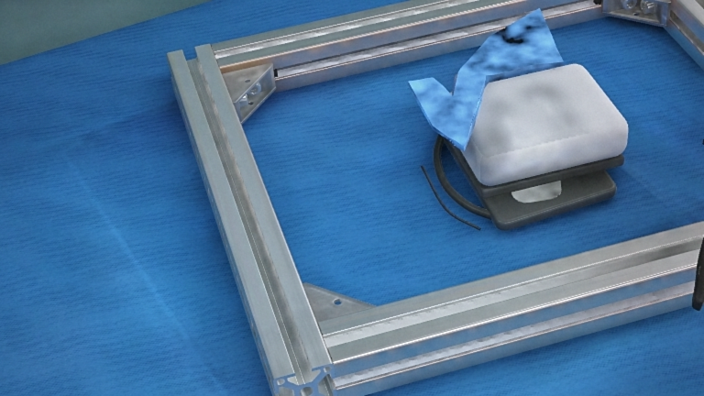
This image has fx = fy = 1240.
In camera coordinates, the case @ [579, 117] has a depth of 706 mm.
Measured from the camera, the closer of the surface at [628, 50] and the surface at [676, 355] is the surface at [676, 355].
The straight-line distance between the surface at [676, 355] and the case @ [579, 117] is 155 mm.
Looking through the camera, the surface at [554, 345] is about 631 mm away.
